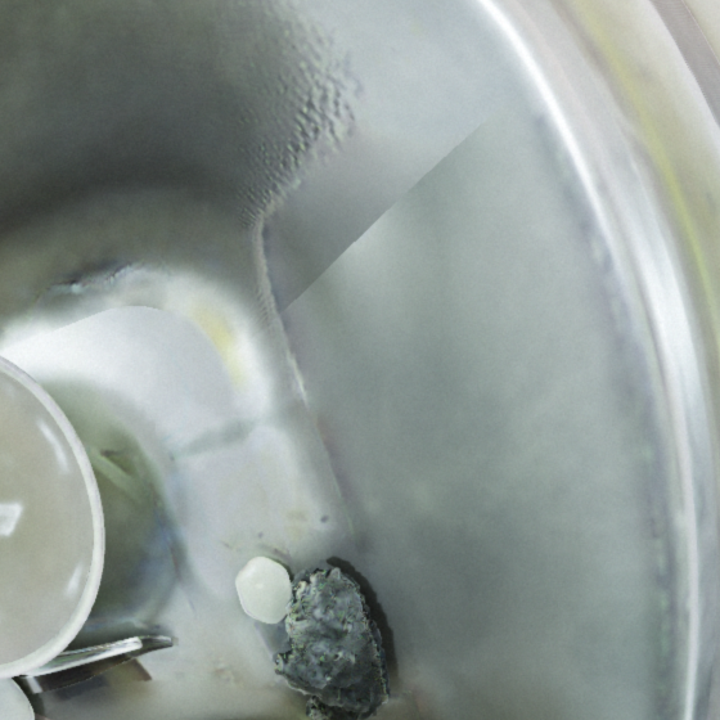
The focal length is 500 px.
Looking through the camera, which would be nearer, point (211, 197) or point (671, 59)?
point (671, 59)

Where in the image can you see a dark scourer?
(324, 652)

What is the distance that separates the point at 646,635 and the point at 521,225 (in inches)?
2.91

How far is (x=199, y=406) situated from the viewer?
7.26 inches

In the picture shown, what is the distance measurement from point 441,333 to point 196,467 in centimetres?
12.0

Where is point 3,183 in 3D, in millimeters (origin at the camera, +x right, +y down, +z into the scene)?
(-106, -58, 117)

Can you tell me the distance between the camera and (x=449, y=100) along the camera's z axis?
3.04 inches

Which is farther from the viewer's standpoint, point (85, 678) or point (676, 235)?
point (85, 678)

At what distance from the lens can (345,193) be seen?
0.397 feet

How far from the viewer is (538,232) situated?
0.072m

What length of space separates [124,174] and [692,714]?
0.213 meters

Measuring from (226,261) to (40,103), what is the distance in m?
0.096

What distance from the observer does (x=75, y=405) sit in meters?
0.169

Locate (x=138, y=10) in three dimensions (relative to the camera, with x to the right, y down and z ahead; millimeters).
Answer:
(-45, -78, 82)

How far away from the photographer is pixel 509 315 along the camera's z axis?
0.085 m

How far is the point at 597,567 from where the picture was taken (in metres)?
0.079

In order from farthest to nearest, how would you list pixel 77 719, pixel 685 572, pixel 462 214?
pixel 77 719 → pixel 462 214 → pixel 685 572

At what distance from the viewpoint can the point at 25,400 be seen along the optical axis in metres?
0.132
